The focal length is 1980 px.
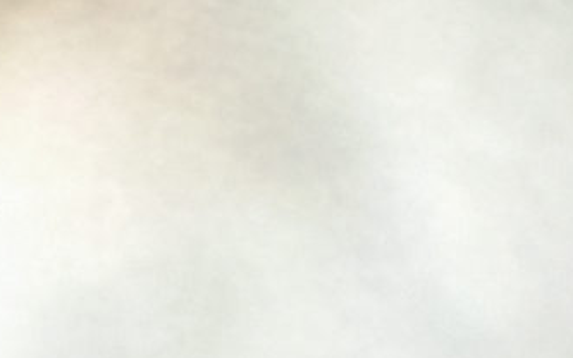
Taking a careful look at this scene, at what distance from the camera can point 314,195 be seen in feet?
1.018

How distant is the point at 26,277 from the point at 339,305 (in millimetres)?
48

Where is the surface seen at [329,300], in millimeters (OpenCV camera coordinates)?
(7, 18, 302)

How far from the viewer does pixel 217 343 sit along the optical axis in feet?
0.969

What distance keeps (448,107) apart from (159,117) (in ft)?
0.159

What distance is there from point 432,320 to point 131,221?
4.9 centimetres

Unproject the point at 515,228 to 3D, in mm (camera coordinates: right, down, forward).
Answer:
(37, 8, 318)

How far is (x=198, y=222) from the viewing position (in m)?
0.304

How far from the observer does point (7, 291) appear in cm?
29.4

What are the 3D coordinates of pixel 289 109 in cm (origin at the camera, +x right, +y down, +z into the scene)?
(0.1, -1.1, 31.7)

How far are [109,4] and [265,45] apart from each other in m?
0.027

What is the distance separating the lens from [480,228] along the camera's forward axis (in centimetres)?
31.6

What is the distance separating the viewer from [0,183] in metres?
0.304

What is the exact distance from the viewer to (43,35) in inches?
12.66

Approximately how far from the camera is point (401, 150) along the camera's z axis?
1.044ft

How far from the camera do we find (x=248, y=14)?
326 mm

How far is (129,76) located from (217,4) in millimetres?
21
